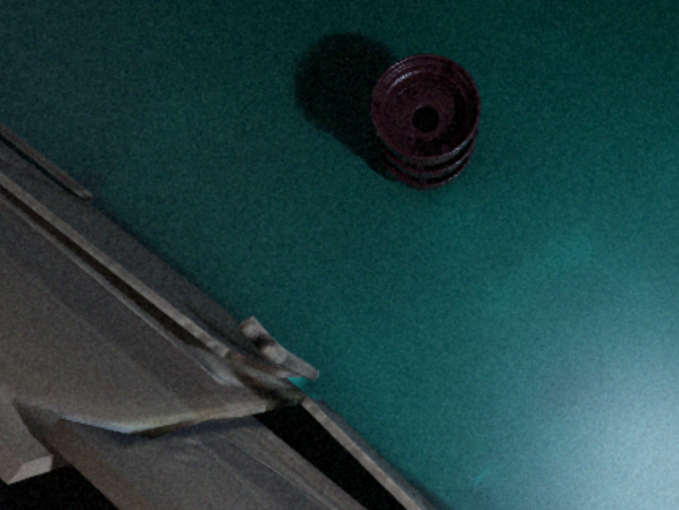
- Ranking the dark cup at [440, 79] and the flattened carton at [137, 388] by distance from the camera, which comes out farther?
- That's the dark cup.
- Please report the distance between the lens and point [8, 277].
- Its depth is about 29.5cm.
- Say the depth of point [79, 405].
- Approximately 23.3cm.
